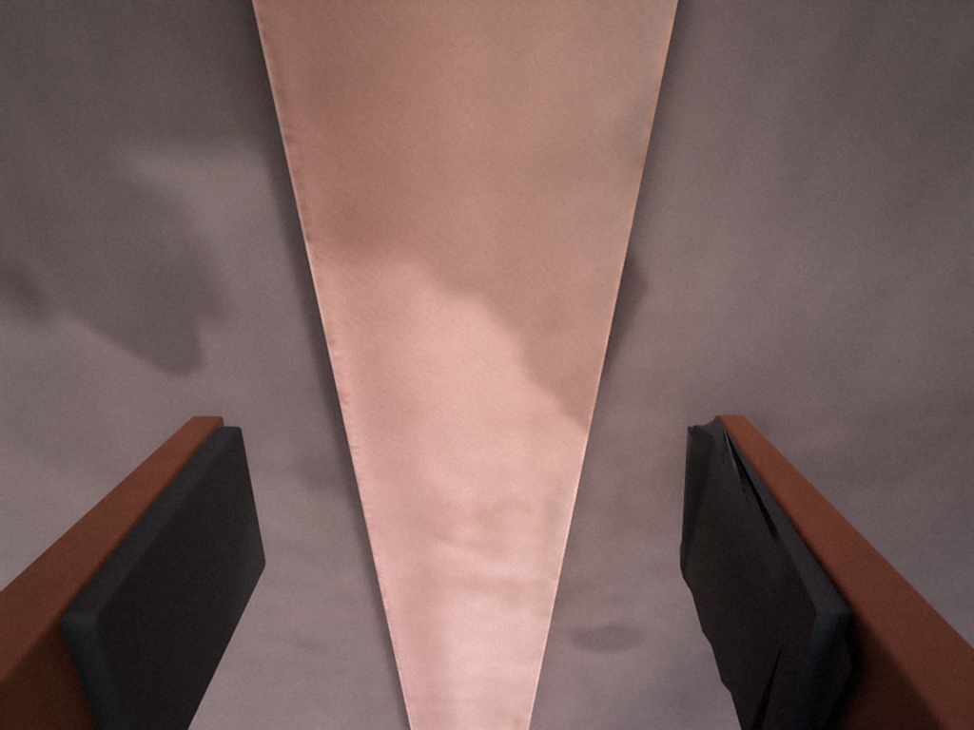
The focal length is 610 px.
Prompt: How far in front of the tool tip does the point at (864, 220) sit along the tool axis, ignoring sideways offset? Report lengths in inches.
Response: 0.6 in

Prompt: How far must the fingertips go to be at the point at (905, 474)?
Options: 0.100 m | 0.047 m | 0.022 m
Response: 0.100 m

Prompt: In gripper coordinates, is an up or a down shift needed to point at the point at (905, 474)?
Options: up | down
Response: down

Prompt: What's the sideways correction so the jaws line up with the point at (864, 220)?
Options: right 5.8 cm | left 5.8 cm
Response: right 5.8 cm

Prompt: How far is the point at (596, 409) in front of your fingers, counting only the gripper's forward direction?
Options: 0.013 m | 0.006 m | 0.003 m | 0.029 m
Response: 0.029 m

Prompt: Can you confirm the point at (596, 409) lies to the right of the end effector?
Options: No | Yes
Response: Yes

